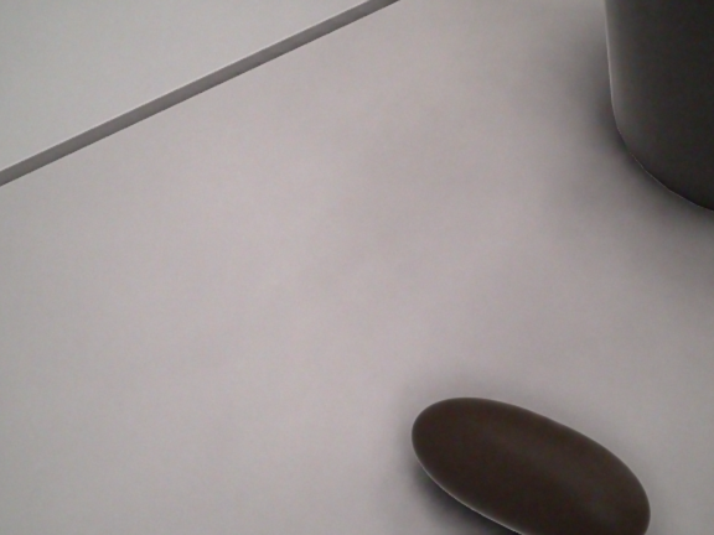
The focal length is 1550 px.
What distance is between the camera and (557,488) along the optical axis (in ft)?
1.079

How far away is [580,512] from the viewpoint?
0.328 metres

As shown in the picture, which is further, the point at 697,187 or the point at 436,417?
the point at 697,187

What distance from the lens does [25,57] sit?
0.460 meters

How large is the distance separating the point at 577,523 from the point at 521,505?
0.013 m

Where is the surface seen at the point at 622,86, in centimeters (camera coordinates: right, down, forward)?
(6.8, -4.6, 39.5)

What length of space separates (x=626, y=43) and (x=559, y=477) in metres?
0.113

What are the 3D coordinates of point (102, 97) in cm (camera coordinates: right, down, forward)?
(-7.3, -4.9, 44.7)

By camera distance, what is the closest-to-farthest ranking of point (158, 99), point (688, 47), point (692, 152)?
1. point (688, 47)
2. point (692, 152)
3. point (158, 99)

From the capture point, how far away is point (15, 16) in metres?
0.471

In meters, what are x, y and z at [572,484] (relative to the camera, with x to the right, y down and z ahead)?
(0.046, 0.046, 0.328)

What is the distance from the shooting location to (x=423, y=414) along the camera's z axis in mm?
349

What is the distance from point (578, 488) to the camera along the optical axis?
0.328 meters

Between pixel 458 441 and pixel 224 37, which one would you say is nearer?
pixel 458 441

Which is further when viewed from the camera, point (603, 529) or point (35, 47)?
point (35, 47)

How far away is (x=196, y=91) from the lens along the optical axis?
451 mm

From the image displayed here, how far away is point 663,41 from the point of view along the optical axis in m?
0.359

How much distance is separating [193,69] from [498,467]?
0.173 metres

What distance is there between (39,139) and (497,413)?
170 millimetres

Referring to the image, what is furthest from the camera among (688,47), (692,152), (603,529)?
(692,152)

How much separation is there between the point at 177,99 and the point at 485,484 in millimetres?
169

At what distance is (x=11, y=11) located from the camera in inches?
18.62
